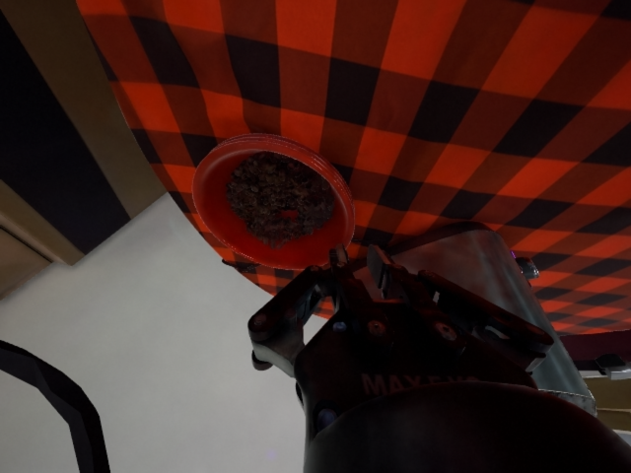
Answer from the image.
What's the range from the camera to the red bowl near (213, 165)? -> 15.0 cm
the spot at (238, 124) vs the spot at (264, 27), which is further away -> the spot at (238, 124)
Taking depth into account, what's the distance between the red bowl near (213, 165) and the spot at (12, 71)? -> 48.8 cm
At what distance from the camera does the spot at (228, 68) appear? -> 15.0 cm
